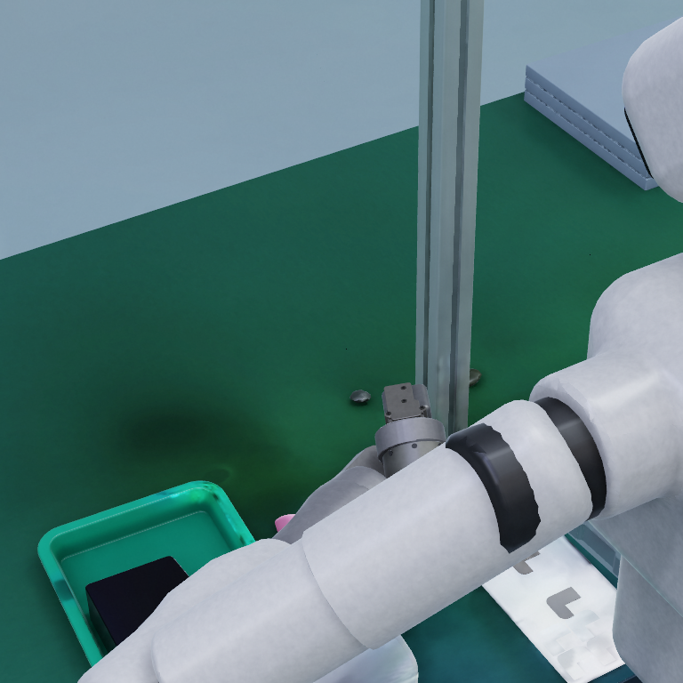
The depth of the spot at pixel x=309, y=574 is 1.03 meters.
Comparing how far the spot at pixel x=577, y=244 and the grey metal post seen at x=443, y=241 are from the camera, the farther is the spot at pixel x=577, y=244.
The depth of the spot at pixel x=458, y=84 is 1.47 meters.
